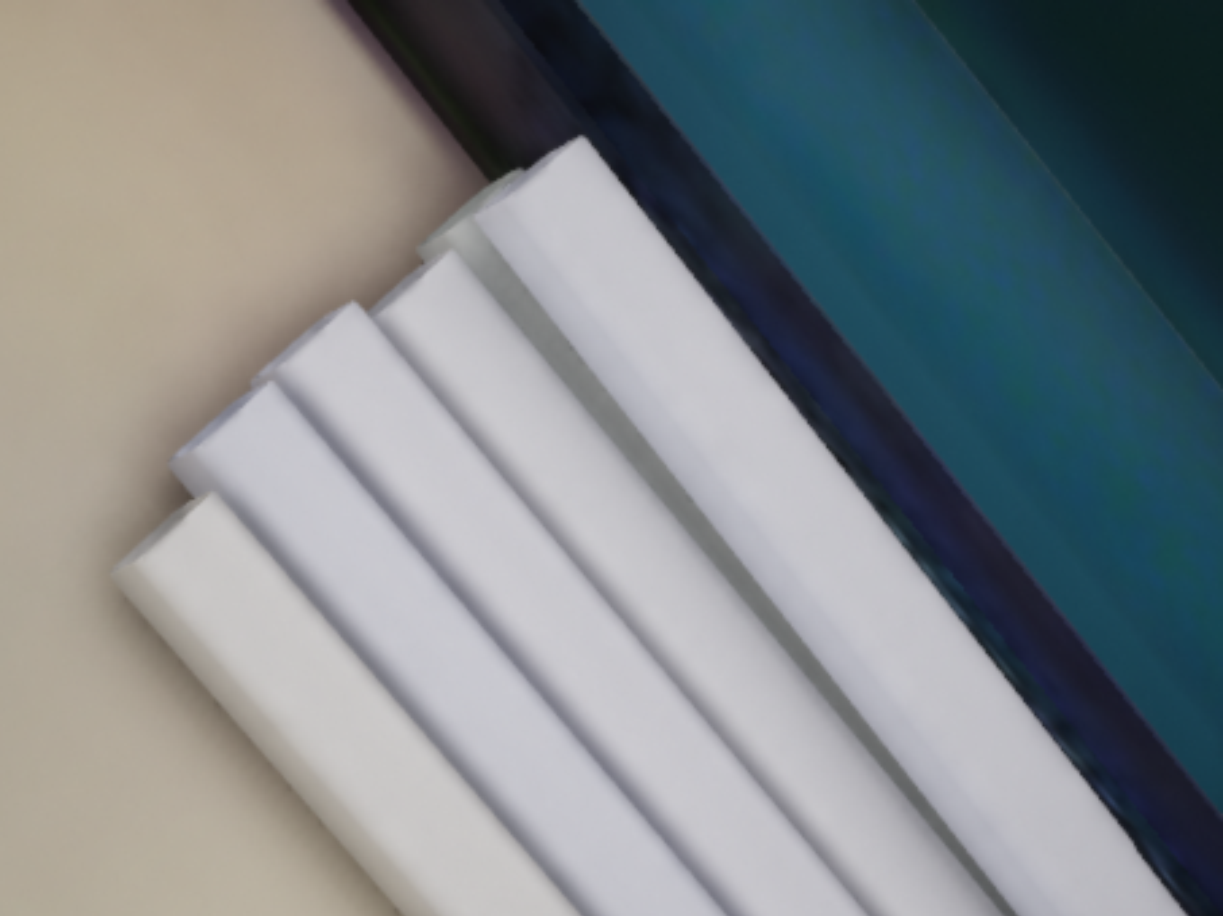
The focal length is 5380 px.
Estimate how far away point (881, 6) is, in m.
0.924
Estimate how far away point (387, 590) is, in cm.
82.7
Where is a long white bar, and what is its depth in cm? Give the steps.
Location: (460, 879)
Edges: (346, 846), (446, 759)
Span in the image = √((446 - 346)² + (846 - 759)²) = 133 px
Physical span ≈ 2.1 cm
Distance = focal length · physical span / span in the image = 5380 · 2.1 / 133 = 84.9 cm
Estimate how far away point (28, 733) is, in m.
0.823
